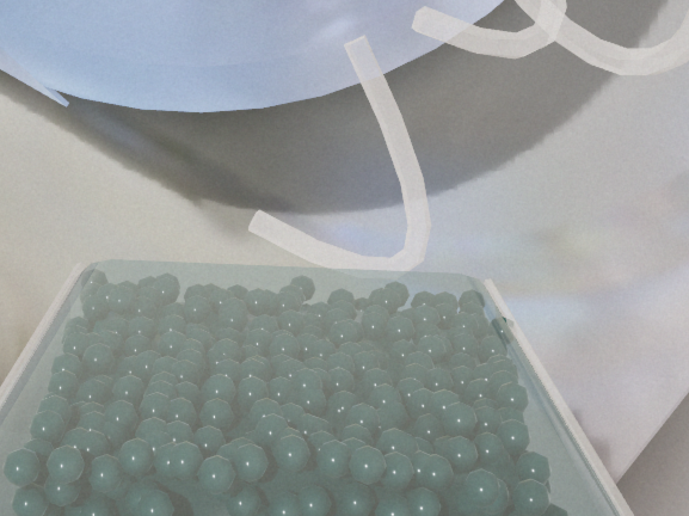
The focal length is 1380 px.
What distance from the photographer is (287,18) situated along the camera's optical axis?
0.18 metres

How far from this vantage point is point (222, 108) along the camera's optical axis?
175 millimetres

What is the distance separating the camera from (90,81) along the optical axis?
6.81 inches

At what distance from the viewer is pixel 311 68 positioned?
0.568ft

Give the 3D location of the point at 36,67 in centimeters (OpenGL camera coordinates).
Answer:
(-3.9, 2.4, -17.2)

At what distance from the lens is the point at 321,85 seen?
17.4cm

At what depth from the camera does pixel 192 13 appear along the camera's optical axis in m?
0.18

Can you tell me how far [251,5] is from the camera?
0.19 m

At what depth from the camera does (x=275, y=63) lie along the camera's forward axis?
0.17m

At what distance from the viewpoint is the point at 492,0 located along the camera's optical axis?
17.1 cm
